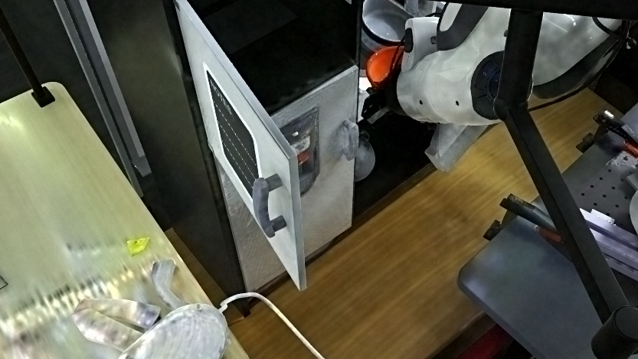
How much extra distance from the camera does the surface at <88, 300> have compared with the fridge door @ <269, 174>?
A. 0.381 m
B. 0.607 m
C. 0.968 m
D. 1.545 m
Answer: A. 0.381 m
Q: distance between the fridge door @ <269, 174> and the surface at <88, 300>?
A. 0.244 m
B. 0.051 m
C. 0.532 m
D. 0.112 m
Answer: C. 0.532 m
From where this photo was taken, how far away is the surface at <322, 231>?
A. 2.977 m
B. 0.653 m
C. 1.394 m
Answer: C. 1.394 m
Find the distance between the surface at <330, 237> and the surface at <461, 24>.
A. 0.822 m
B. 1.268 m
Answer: A. 0.822 m
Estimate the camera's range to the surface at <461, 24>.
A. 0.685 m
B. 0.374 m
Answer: A. 0.685 m
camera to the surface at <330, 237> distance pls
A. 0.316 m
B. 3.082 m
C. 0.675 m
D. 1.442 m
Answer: D. 1.442 m
